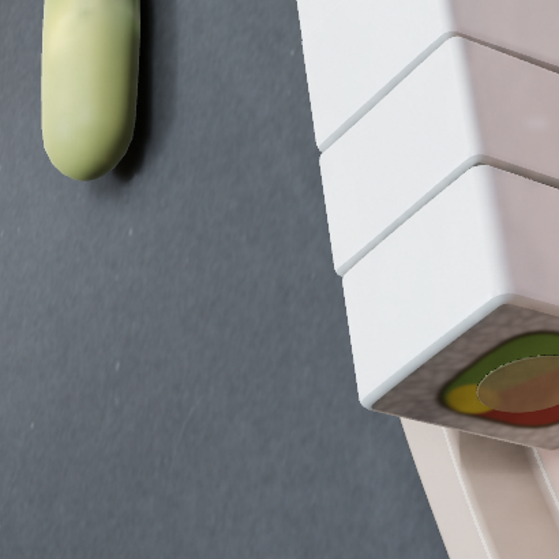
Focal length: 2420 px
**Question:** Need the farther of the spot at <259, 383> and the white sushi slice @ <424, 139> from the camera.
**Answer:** the spot at <259, 383>

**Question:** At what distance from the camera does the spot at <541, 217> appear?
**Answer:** 333 mm

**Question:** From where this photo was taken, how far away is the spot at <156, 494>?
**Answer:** 460 mm

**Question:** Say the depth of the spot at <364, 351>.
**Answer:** 343 mm

